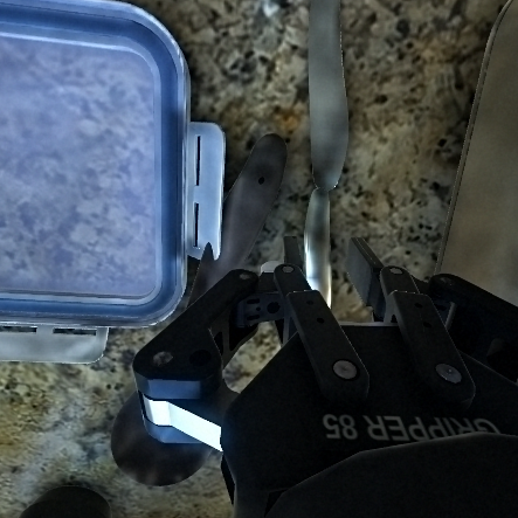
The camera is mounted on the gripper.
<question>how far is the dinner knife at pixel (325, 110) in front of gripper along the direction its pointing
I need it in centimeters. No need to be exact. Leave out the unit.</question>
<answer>2</answer>
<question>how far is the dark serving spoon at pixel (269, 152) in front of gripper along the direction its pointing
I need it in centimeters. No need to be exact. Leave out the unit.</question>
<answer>1</answer>
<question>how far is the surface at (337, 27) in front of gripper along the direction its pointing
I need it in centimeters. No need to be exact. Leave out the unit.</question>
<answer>3</answer>
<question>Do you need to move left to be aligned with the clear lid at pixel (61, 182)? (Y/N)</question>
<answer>Y</answer>
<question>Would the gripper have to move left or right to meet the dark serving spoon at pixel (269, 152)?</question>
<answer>left</answer>
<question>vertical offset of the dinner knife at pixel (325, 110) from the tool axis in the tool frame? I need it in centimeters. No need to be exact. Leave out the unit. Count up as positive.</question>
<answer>8</answer>
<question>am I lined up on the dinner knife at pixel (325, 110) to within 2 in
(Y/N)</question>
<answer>N</answer>
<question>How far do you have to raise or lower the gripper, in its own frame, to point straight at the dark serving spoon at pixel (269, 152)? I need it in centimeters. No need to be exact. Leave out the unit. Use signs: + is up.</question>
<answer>5</answer>
